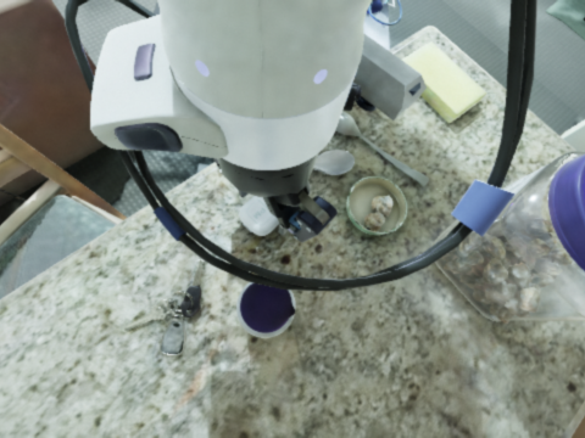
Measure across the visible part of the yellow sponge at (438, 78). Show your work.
Real size ≈ 11.6 cm
Edge pixels: (413, 53), (469, 109)
Size in pixels = √((469 - 413)² + (109 - 53)²) = 79 px
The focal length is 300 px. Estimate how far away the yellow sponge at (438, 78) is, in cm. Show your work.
Depth = focal length · real size / size in pixels = 300 · 11.6 / 79 = 44.1 cm
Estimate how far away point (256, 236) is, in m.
0.354
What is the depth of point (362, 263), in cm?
35.8
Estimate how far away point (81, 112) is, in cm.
109.1
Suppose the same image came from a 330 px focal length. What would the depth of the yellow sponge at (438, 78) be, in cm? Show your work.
Depth = focal length · real size / size in pixels = 330 · 11.6 / 79 = 48.5 cm
